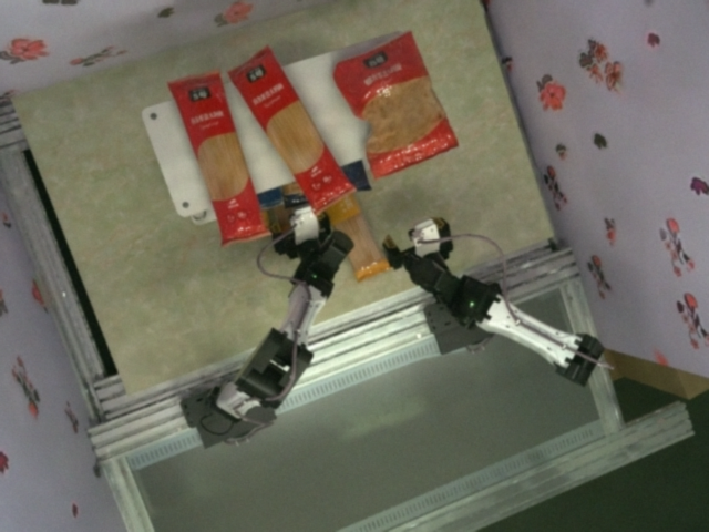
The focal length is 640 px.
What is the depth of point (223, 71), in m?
1.458
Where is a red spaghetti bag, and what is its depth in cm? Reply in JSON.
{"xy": [269, 105], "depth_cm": 111.2}
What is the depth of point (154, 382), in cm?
145.8
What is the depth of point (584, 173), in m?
1.439
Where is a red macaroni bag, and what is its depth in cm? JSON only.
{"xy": [408, 123], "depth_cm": 113.2}
